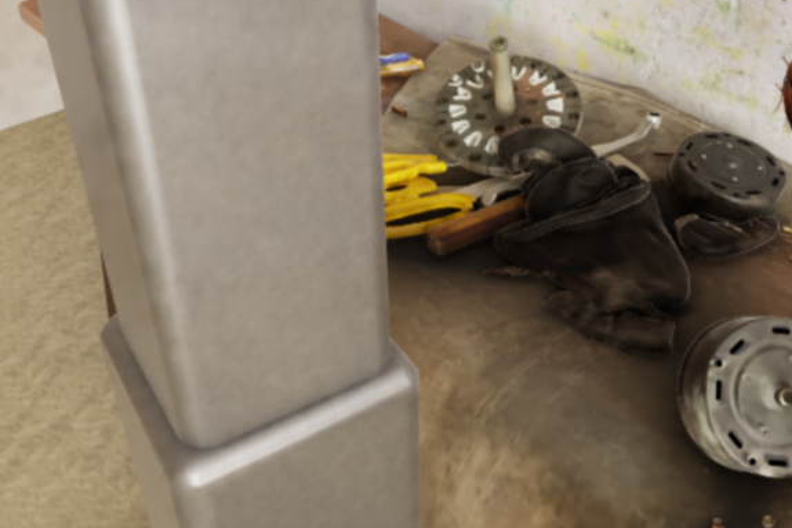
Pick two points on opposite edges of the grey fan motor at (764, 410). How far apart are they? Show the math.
Real span ≈ 8.9 cm
Endpoints: (764, 317), (764, 475)
Span in pixels = 475 − 317 = 158 px
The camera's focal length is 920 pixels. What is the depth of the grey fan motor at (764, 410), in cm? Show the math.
Depth = focal length × real span ÷ span in pixels = 920 × 8.9 ÷ 158 = 51.8 cm
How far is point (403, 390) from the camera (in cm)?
41.0
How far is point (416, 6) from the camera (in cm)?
118.9
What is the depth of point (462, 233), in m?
0.729
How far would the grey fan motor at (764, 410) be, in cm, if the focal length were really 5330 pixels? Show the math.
Depth = focal length × real span ÷ span in pixels = 5330 × 8.9 ÷ 158 = 300.2 cm
